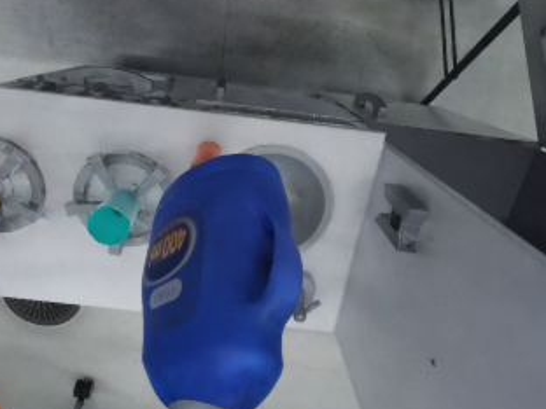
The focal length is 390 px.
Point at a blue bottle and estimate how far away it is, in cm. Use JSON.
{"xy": [224, 346], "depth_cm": 12.4}
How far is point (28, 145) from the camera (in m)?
0.487
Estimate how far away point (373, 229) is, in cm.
47.9
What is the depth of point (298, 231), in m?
0.546
